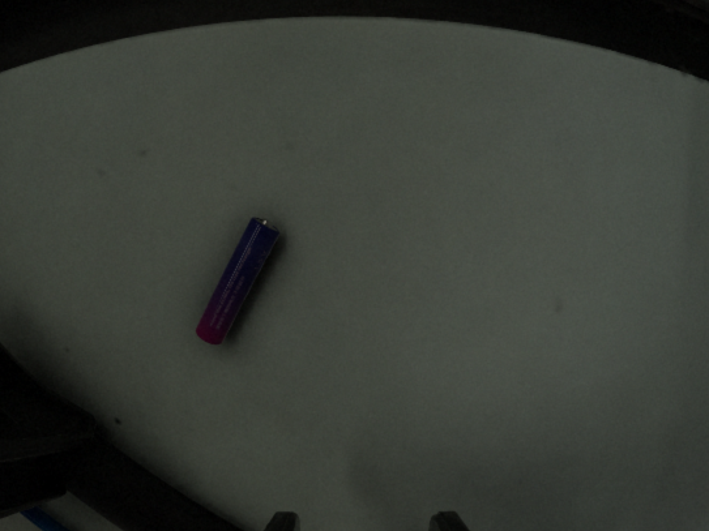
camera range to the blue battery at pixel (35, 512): 5.9 in
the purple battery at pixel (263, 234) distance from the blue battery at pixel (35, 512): 7.7 in
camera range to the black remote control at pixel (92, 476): 5.3 in
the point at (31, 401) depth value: 4.9 in
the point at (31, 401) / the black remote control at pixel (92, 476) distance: 1.6 in
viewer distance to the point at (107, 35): 5.3 in
